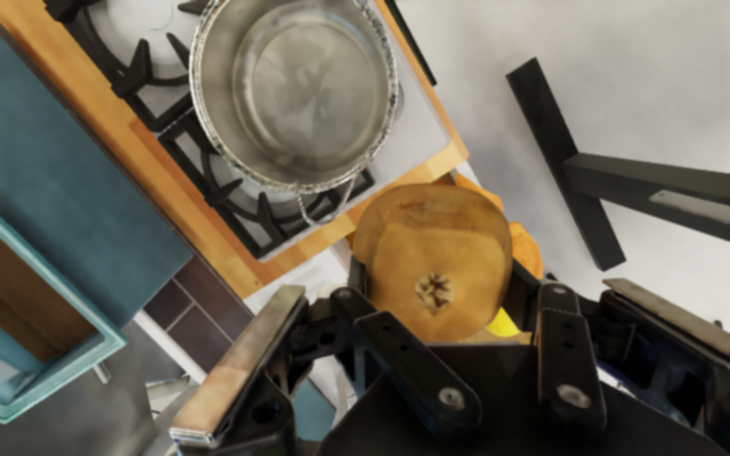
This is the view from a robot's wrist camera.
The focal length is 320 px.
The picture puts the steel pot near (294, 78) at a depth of 246 millimetres.
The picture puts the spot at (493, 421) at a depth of 69 millimetres.
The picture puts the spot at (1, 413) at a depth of 188 millimetres.
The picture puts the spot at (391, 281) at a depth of 140 millimetres.
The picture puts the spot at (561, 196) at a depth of 882 millimetres.
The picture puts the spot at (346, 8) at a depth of 207 millimetres.
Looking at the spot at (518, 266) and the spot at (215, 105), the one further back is the spot at (215, 105).
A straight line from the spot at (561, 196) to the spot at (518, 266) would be 885 millimetres long.
